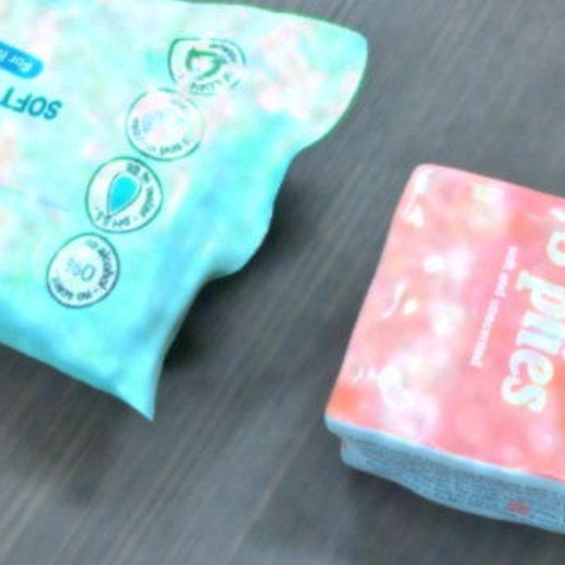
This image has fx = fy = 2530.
depth from camera for the wet wipes packet at (163, 134)
A rough figure will do. Write numbers in words. Forty-four centimetres.
From this vantage point, how far off is the spot at (499, 190)? A rough figure will do. Write numbers in words. Forty-four centimetres.
Between the wet wipes packet at (163, 134) and the spot at (377, 63), how far is it? A rough figure will do. Write numbers in words. Six centimetres.
Depth estimate for the spot at (316, 182), please. A rough figure will do. Write numbers in words. Forty-eight centimetres.
How much distance separates the camera from the spot at (377, 63)? A rough figure will do. Write numbers in words. Forty-nine centimetres.
What's the distance from my viewpoint to the spot at (97, 55)? A rough figure will do. Write numbers in words. Forty-five centimetres.
Estimate the camera's range to the spot at (222, 369). A rough figure will do. Write numbers in words. Forty-six centimetres.
